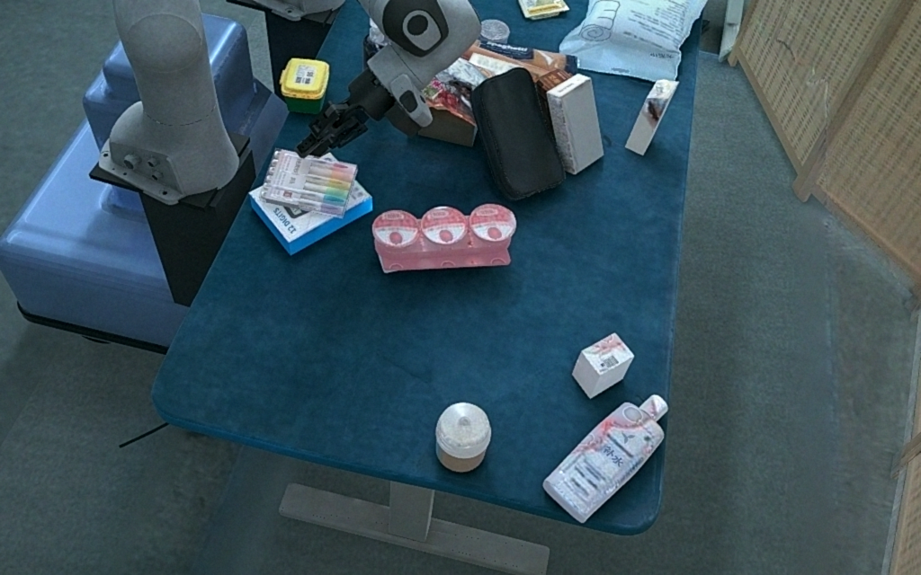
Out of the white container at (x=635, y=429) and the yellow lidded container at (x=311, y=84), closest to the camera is the white container.
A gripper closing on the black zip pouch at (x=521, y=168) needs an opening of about 11 centimeters.
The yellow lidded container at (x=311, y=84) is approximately 8 centimeters in width.
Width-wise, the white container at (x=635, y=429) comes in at 8 centimeters.
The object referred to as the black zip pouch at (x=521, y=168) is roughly 21 centimeters long.
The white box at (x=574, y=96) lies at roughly 144 centimeters from the camera.
